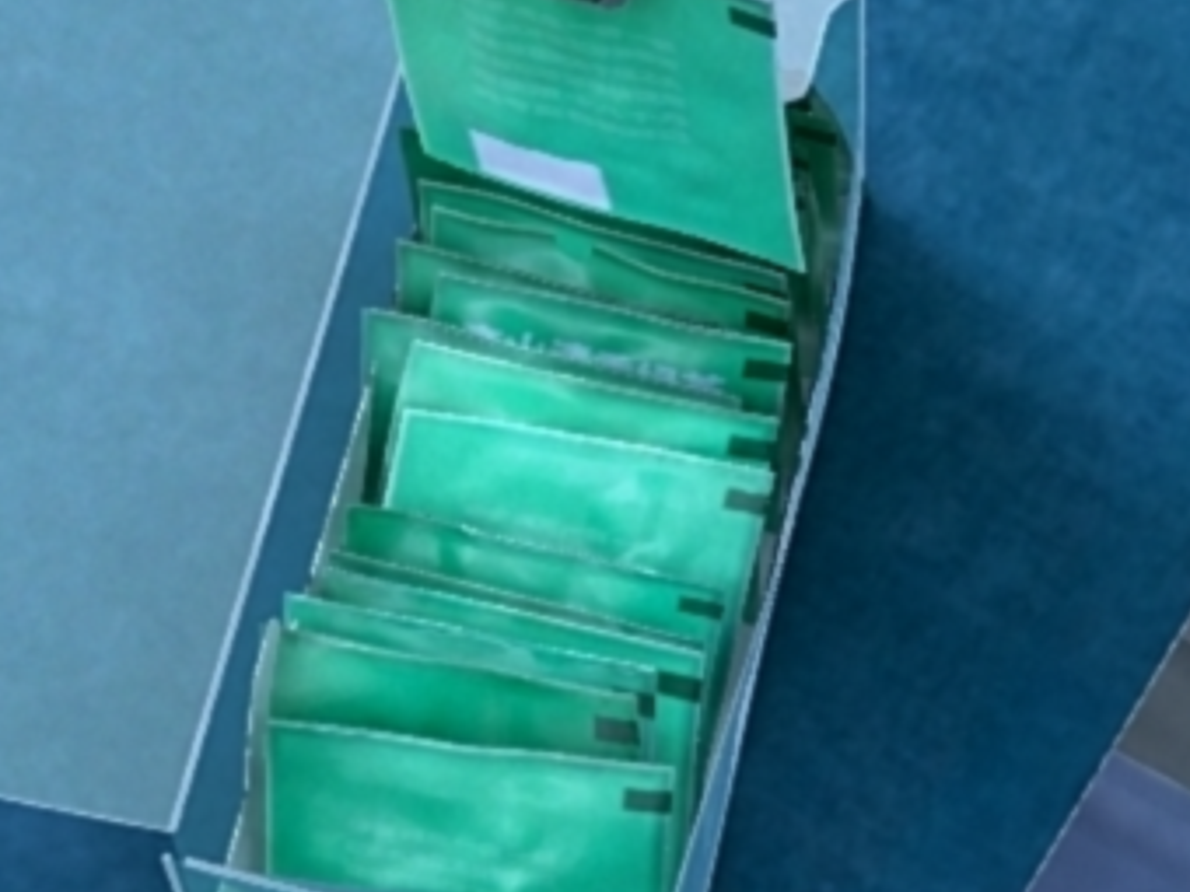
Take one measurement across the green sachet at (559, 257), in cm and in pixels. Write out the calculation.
Actual span ≈ 8.4 cm
Endpoints: (431, 222), (786, 320)
Span in the image = √((786 − 431)² + (320 − 222)²) = 368 px
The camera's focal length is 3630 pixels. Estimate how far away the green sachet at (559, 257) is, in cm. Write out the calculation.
Depth = focal length × actual span / span in the image = 3630 × 8.4 / 368 = 82.9 cm
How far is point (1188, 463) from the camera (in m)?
0.850
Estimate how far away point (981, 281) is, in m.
0.879
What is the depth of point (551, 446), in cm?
79.2
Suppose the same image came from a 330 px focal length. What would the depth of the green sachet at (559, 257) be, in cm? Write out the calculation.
Depth = focal length × actual span / span in the image = 330 × 8.4 / 368 = 7.5 cm
